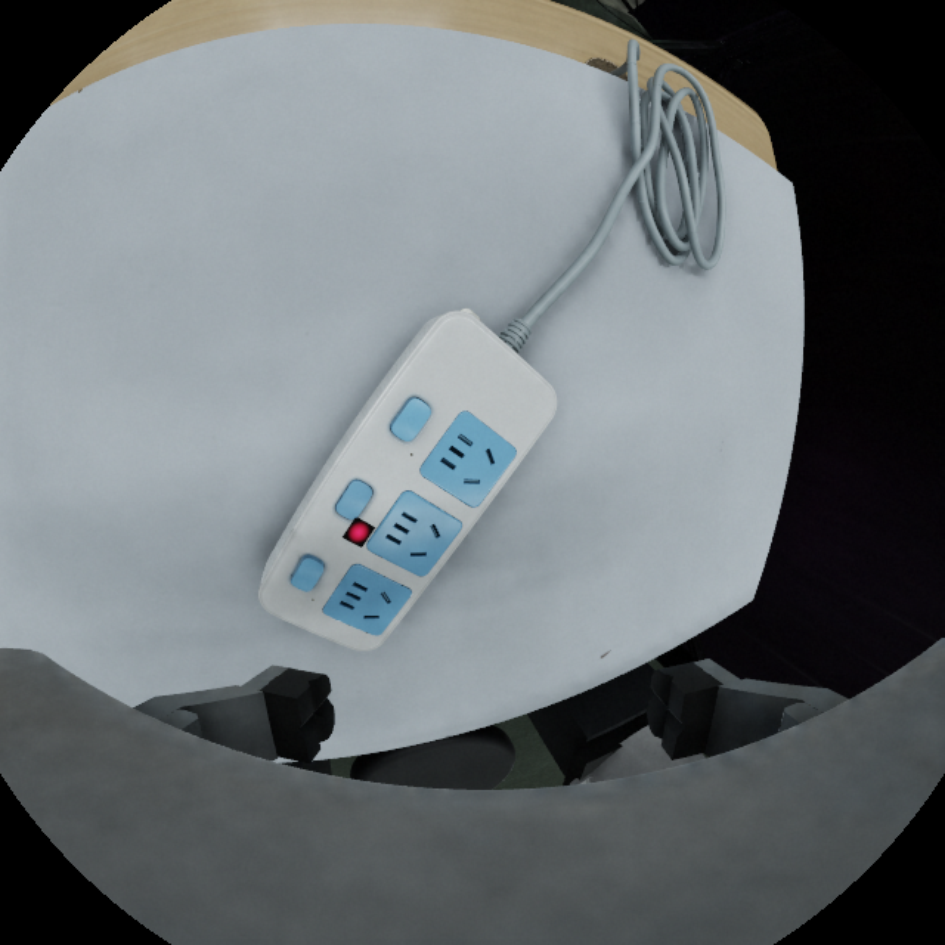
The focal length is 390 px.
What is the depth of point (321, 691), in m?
0.075
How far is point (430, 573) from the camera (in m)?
0.182
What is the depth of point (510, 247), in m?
0.175
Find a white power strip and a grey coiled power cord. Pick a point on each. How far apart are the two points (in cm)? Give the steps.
White power strip: at (464, 425), depth ≈ 16.5 cm
Grey coiled power cord: at (644, 152), depth ≈ 15.9 cm
Difference across the image ≈ 20.2 cm
Depth difference = 16.5 - 15.9 = 0.6 cm
Straight-line distance = sqrt(difference across the image^2 + depth difference^2) = sqrt(20.2^2 + 0.6^2) = 20.2 cm
